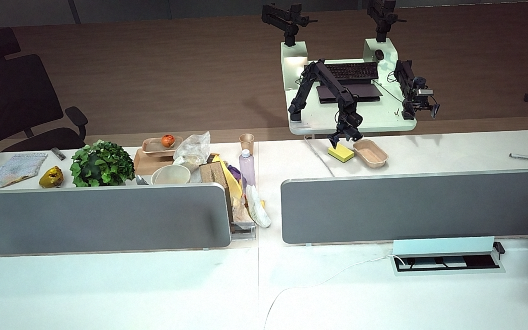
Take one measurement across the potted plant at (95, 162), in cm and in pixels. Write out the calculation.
Real size ≈ 23.9 cm
Edges: (72, 164), (132, 161)
Size in pixels = √((132 − 72)² + (164 − 161)²) = 60 px
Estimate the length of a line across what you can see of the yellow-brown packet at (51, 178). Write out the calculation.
Real size ≈ 9.1 cm
Edges: (45, 173), (60, 186)
Size in pixels = √((60 − 45)² + (186 − 173)²) = 20 px
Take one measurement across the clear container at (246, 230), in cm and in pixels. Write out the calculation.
Real size ≈ 9.9 cm
Edges: (231, 231), (256, 230)
Size in pixels = √((256 − 231)² + (231 − 230)²) = 25 px
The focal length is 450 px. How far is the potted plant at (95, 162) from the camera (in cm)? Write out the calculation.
Depth = focal length × real size ÷ size in pixels = 450 × 23.9 ÷ 60 = 179.2 cm
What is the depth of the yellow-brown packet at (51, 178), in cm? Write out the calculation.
Depth = focal length × real size ÷ size in pixels = 450 × 9.1 ÷ 20 = 204.8 cm
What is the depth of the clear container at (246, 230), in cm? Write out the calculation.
Depth = focal length × real size ÷ size in pixels = 450 × 9.9 ÷ 25 = 178.2 cm
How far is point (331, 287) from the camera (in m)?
1.61
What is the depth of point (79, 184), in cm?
180.2
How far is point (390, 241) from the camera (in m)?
1.76
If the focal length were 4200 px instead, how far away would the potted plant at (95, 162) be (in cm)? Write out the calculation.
Depth = focal length × real size ÷ size in pixels = 4200 × 23.9 ÷ 60 = 1673.0 cm
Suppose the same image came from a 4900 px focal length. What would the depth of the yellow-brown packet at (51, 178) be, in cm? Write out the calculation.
Depth = focal length × real size ÷ size in pixels = 4900 × 9.1 ÷ 20 = 2229.5 cm
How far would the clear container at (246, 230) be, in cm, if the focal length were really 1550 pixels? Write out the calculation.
Depth = focal length × real size ÷ size in pixels = 1550 × 9.9 ÷ 25 = 613.8 cm
